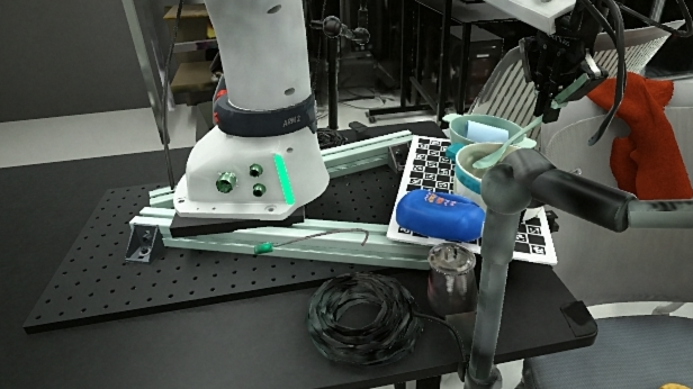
- checking depth order, the light green spoon located at [488, 163] or the lidded cylindrical container located at [460, 256] nearer the camera? Use a full sentence.
- When the light green spoon located at [488, 163] and the lidded cylindrical container located at [460, 256] are compared by distance to the camera, the closer is the lidded cylindrical container.
- How wide do my fingers need to spread to hold the lidded cylindrical container located at [460, 256]? Use a full sentence.
- The true width of the lidded cylindrical container located at [460, 256] is 36mm.
- Along its longest axis, how long is the lidded cylindrical container located at [460, 256]? Use a full sentence.
- The actual length of the lidded cylindrical container located at [460, 256] is close to 53mm.
- How far away from the viewer does the blue bottle located at [453, 209] sit? Use a full sentence.
- Seen from the camera, the blue bottle located at [453, 209] lies at a depth of 532mm.
